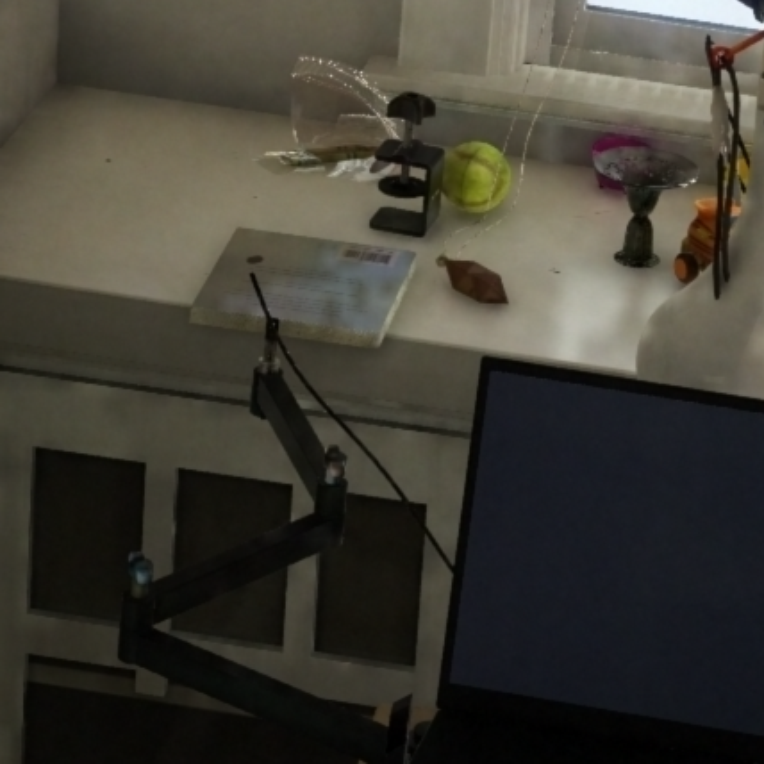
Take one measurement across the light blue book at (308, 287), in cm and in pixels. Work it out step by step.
Physical span ≈ 16.3 cm
Edge pixels: (210, 274), (401, 300)
Apparent span = √((401 − 210)² + (300 − 274)²) = 193 px
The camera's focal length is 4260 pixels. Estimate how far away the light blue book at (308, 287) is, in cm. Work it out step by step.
Distance from the camera = focal length × physical span / apparent span = 4260 × 16.3 / 193 = 359.8 cm
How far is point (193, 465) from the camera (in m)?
3.643
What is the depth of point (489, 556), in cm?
289.7
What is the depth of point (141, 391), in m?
3.627
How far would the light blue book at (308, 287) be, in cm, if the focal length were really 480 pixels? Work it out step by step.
Distance from the camera = focal length × physical span / apparent span = 480 × 16.3 / 193 = 40.5 cm
